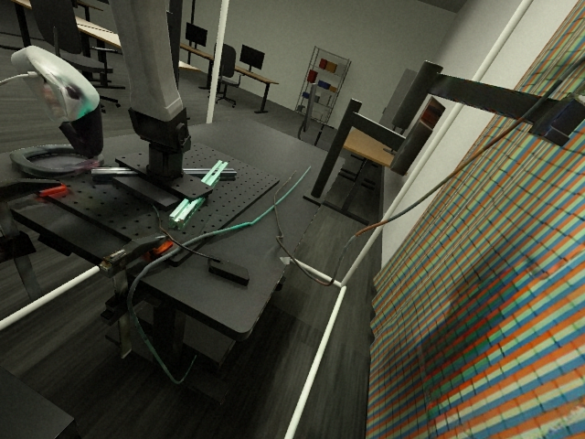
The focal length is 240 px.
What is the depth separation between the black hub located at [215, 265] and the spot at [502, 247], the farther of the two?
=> 369 mm
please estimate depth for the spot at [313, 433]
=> 1017 mm
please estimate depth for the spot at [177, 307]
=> 345 mm
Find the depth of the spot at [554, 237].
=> 602 mm
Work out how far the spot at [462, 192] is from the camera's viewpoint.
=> 1161 mm
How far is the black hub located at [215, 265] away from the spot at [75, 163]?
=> 403 mm
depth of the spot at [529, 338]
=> 543 mm
